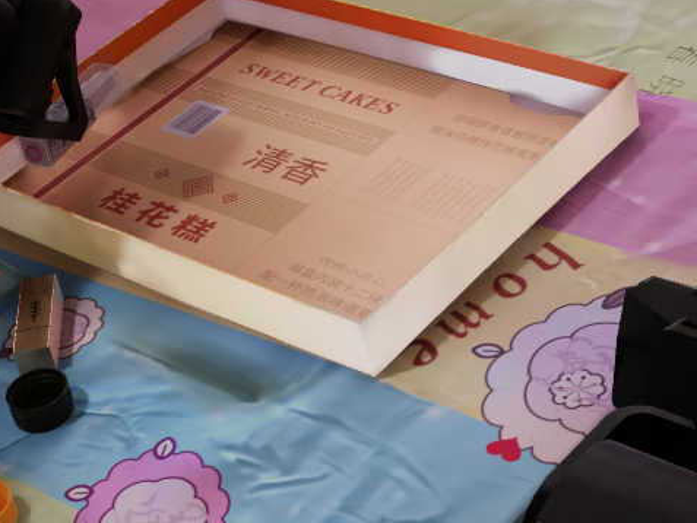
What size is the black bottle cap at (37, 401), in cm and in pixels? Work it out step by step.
Real size ≈ 3.0 cm
Edges: (10, 410), (71, 390)
Size in pixels = √((71 - 10)² + (410 - 390)²) = 64 px
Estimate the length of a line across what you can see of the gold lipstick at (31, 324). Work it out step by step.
Real size ≈ 2.4 cm
Edges: (16, 323), (61, 327)
Size in pixels = √((61 - 16)² + (327 - 323)²) = 45 px
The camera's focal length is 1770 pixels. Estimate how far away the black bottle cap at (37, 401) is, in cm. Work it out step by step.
Depth = focal length × real size / size in pixels = 1770 × 3.0 / 64 = 83.0 cm
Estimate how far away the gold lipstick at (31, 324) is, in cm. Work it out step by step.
Depth = focal length × real size / size in pixels = 1770 × 2.4 / 45 = 94.4 cm
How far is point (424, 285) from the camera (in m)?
0.823
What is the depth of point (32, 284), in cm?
90.2
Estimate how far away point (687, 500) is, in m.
0.462
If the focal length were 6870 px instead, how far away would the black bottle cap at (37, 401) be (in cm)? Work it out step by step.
Depth = focal length × real size / size in pixels = 6870 × 3.0 / 64 = 322.0 cm
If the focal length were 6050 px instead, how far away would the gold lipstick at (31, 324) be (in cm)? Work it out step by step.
Depth = focal length × real size / size in pixels = 6050 × 2.4 / 45 = 322.7 cm
